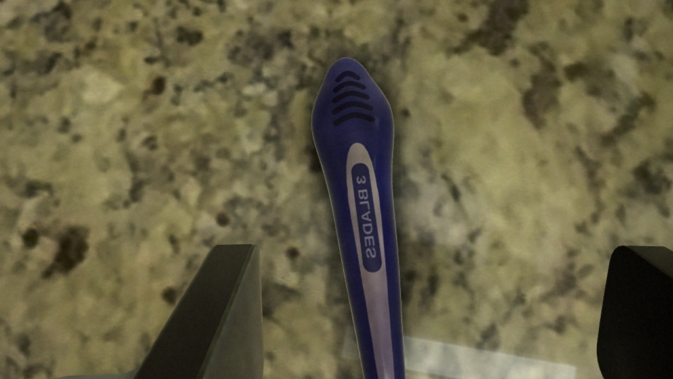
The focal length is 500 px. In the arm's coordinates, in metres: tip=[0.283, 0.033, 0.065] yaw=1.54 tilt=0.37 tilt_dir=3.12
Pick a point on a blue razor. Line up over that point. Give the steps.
Blue razor: at (347, 170)
Spot straight below the gripper: (399, 278)
Error right in the image ≈ -0.012 m
Error up in the image ≈ 0.025 m
Image right, in the arm's axes = (cos(yaw), sin(yaw)) = (cos(1.54), sin(1.54)) = (0.031, 1.000)
Image up, in the arm's axes = (-sin(yaw), cos(yaw)) = (-1.000, 0.031)
Move = error right × image right + error up × image up = -0.012 × (0.031, 1.000) + 0.025 × (-1.000, 0.031) = (-0.025, -0.011) m
Target = tip + move = (0.283, 0.033) + (-0.025, -0.011) = (0.258, 0.022) m
Length of the move = √((-0.025)² + (-0.011)²) = 0.027 m
Lined up to begin with (within 0.02 m)? 0.027 ≥ 0.02, so no
